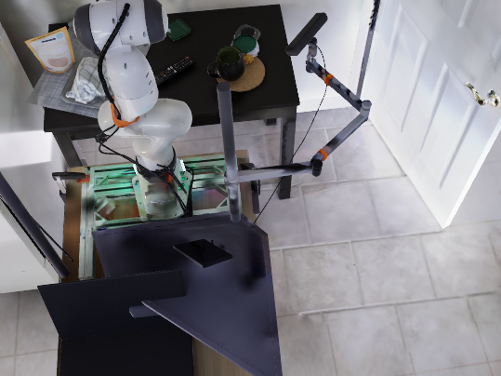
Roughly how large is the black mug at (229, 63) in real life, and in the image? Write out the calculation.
True span ≈ 12.4 cm
Opposite edges: (220, 78), (239, 49)
Span in the image = √((239 − 220)² + (78 − 49)²) = 35 px
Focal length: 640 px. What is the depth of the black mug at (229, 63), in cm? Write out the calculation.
Distance = focal length × true span ÷ span in the image = 640 × 12.4 ÷ 35 = 226.7 cm
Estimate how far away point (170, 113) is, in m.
1.734
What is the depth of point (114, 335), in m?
1.835
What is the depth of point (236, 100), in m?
2.299
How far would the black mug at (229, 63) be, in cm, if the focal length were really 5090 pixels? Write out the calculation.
Distance = focal length × true span ÷ span in the image = 5090 × 12.4 ÷ 35 = 1803.3 cm
